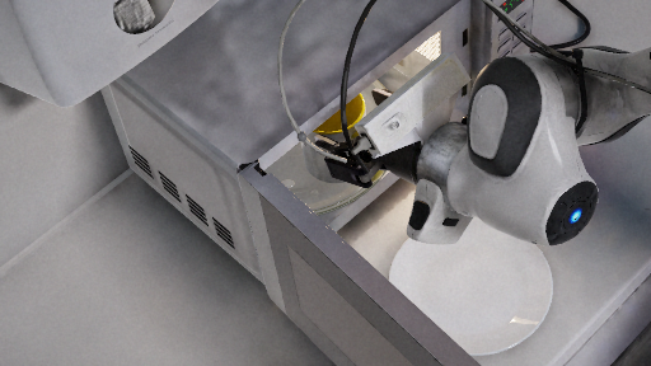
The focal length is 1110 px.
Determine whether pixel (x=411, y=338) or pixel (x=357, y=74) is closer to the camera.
Pixel (x=411, y=338), by the look of it.
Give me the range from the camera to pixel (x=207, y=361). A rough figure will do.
Looks like 50 inches.
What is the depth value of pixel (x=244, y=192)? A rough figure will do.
That's 44 inches.
